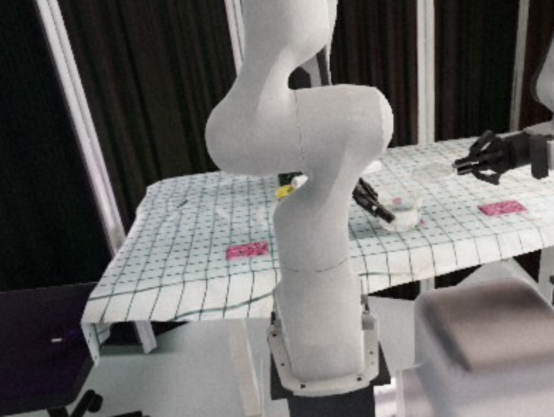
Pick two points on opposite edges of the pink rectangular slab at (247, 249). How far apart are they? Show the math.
Physical size ≈ 9.5 cm
Edges: (226, 253), (268, 247)
Size in pixels = sqrt((268 - 226)^2 + (253 - 247)^2) = 42 px
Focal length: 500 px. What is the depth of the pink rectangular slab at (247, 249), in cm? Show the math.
Depth = focal length * physical size / size in pixels = 500 * 9.5 / 42 = 113.1 cm
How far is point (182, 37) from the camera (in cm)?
172.6
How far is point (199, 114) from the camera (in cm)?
183.9
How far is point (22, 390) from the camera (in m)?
1.156
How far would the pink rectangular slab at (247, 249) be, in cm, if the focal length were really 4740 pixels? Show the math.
Depth = focal length * physical size / size in pixels = 4740 * 9.5 / 42 = 1072.1 cm
